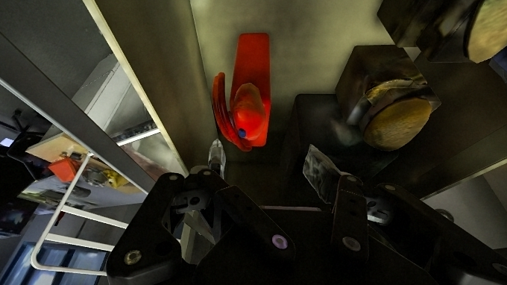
Input: Give the two-axis move, ignoring depth, that centers the gripper on the point at (x=369, y=98).
Output: Roughly 14.3 centimetres to the right and 3.0 centimetres up.
Input: The point at (x=248, y=114): lateral and vertical shift needed to align the TCP?
Output: 1.2 centimetres to the left and 3.2 centimetres up.
Input: How far ahead along the tool axis is the point at (x=248, y=114) from the TCP?
Output: 0.5 centimetres from the fingertips.
Input: Compute the distance along the gripper's forward axis from the finger tips to the point at (x=369, y=98).
Output: Roughly 8.4 centimetres ahead of the tips.
Input: depth of the point at (x=420, y=119)
Output: That's 22.3 centimetres.
Input: Tell me which way, left or right, the TCP should go for the point at (x=420, y=119).
Output: Right.
